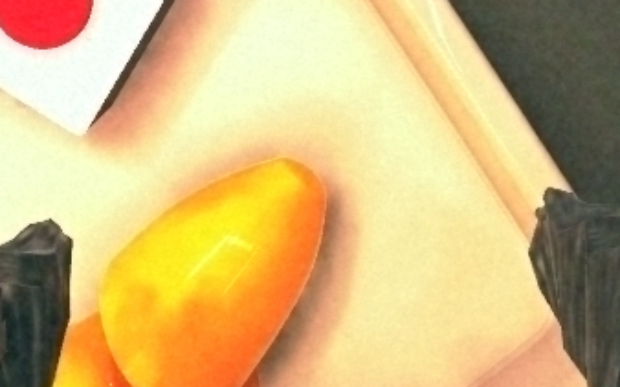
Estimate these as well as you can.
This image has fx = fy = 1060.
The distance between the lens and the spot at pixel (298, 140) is 20 cm.
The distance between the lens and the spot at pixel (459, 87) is 19 cm.
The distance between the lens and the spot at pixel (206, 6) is 20 cm.
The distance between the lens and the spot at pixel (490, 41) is 20 cm.
